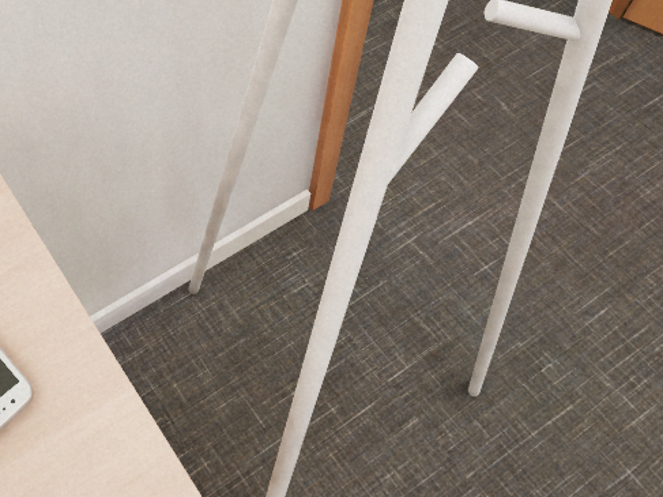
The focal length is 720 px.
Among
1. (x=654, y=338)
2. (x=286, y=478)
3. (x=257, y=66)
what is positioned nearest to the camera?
(x=257, y=66)

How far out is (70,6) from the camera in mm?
645

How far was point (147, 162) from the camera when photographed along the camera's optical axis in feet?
3.017

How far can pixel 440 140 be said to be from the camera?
1.471 meters

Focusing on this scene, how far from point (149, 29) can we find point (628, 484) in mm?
970

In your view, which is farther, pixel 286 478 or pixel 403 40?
pixel 286 478

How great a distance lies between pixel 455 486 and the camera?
1144mm

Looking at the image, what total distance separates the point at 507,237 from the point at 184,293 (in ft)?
1.948

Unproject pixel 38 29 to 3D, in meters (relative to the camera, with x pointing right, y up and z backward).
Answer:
(-0.278, 0.209, -0.639)

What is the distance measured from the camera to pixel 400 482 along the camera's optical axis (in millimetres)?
1135

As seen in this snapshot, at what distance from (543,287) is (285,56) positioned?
0.657 metres

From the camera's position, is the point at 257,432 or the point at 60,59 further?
the point at 257,432

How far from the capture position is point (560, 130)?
0.569 metres

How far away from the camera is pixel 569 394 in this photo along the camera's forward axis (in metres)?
1.244

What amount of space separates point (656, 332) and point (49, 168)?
1.034 m

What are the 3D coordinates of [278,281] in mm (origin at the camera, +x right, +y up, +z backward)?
(-100, -57, -1274)

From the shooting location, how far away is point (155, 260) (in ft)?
3.736
